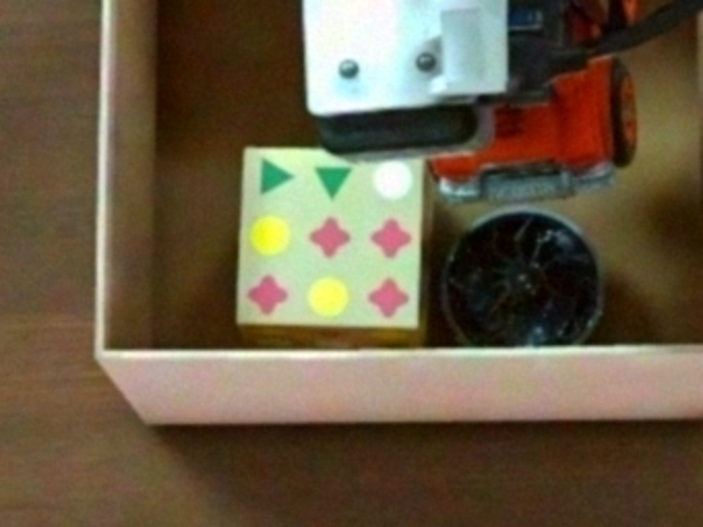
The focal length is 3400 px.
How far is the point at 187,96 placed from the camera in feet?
3.647

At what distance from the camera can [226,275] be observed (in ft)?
3.603

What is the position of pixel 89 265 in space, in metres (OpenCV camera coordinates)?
(-0.085, 0.001, 1.105)

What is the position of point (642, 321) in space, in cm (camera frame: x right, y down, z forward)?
(9.3, 1.9, 108.6)

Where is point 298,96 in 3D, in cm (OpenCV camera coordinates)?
(-1.7, -5.5, 110.9)

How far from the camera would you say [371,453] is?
1086 millimetres

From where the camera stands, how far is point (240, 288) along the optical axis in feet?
3.412

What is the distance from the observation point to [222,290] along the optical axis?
3.600 ft

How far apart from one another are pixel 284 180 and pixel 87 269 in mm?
91

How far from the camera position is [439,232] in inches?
43.17

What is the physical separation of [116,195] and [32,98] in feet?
0.345

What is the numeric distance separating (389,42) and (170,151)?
23.2 cm

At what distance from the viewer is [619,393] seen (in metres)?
1.040

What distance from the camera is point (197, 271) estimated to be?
109.9 cm

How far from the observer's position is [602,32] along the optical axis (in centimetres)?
101.6
